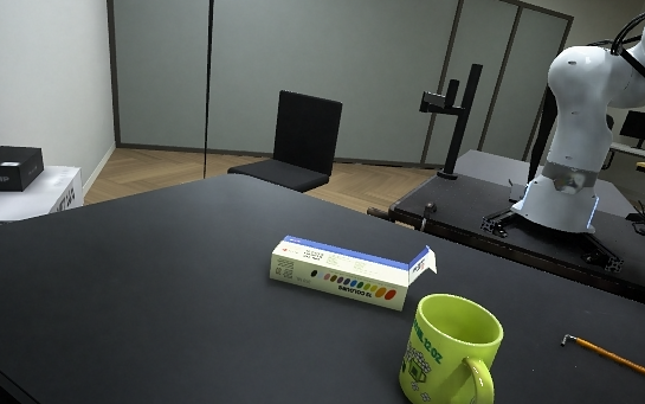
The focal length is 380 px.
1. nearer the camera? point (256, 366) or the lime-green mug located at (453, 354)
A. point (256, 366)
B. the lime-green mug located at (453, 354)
B.
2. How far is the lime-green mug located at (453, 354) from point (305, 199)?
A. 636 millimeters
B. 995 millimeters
A.
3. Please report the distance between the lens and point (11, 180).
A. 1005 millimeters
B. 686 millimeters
A.
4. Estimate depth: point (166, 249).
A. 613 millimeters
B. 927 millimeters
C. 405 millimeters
A.
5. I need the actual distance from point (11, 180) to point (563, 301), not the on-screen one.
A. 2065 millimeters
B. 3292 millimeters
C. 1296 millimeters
C.
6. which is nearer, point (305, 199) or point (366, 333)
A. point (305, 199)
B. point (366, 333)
B.
